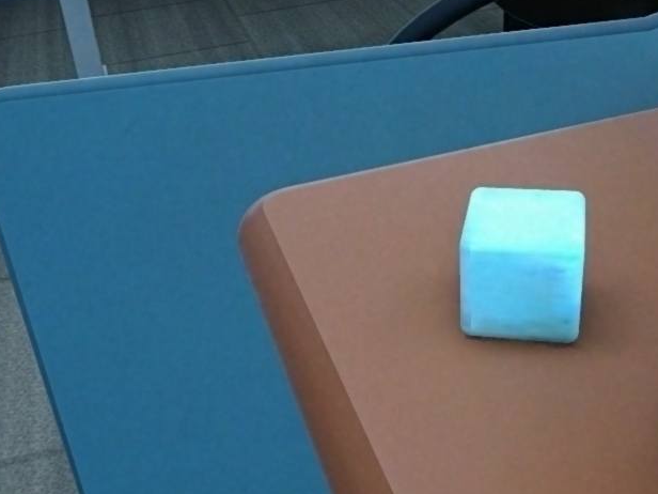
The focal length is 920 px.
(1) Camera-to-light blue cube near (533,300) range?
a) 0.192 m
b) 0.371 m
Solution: a)
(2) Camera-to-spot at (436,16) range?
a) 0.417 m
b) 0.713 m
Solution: b)
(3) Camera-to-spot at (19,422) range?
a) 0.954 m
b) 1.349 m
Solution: b)
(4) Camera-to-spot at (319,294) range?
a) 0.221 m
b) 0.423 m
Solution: a)
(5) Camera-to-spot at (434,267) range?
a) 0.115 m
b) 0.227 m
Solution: b)
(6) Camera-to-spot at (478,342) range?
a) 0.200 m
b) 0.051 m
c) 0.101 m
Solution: a)
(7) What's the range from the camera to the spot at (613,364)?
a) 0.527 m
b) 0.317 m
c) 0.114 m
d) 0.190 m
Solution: d)
